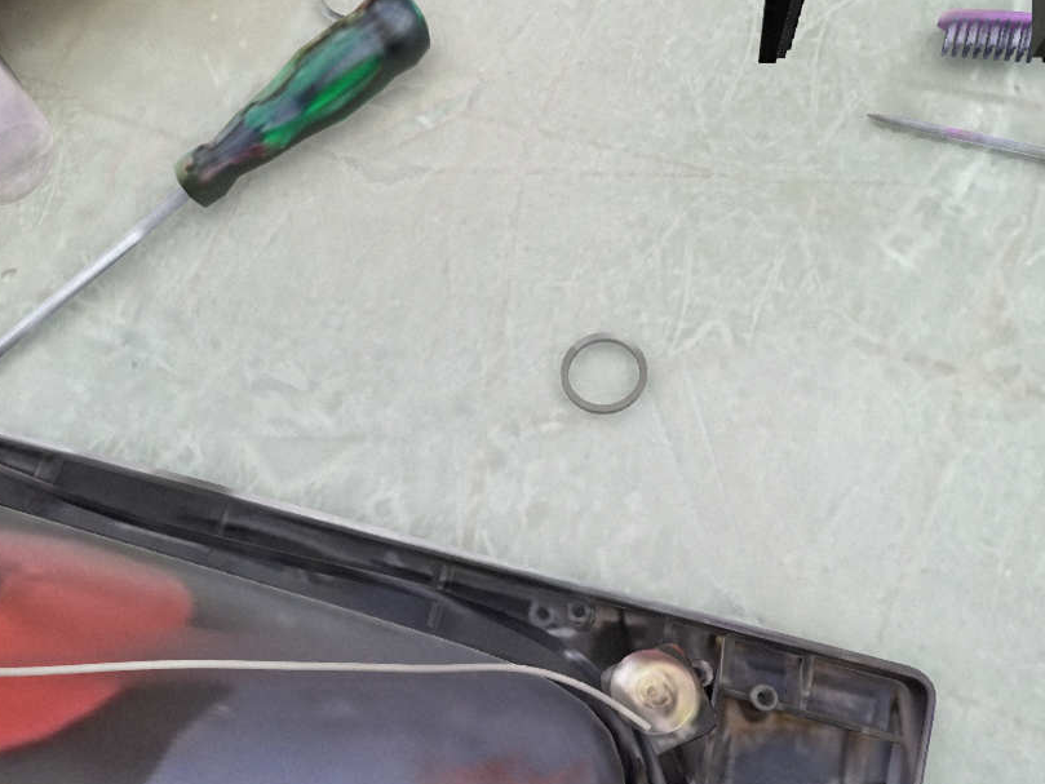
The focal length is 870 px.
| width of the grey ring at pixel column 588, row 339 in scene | 3.0 cm |
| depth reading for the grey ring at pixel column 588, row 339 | 31.4 cm |
